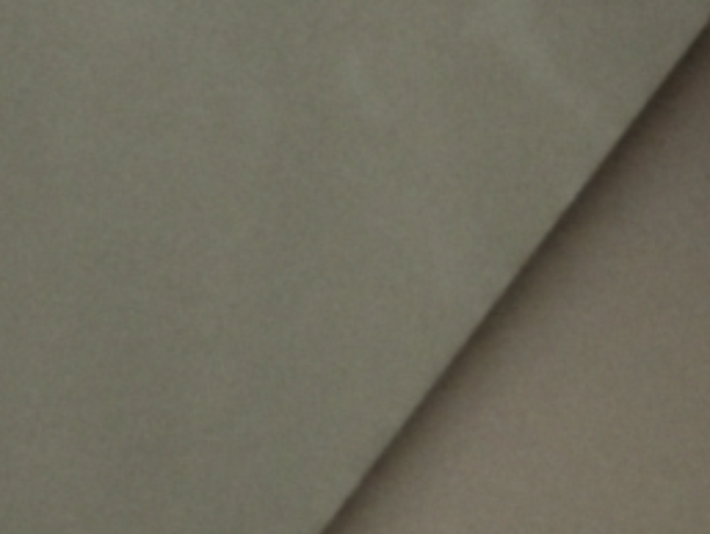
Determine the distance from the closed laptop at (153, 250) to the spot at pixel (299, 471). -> 9 cm
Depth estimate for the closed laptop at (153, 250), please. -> 80 cm
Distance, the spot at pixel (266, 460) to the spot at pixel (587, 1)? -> 20 cm
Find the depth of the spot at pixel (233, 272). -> 80 cm
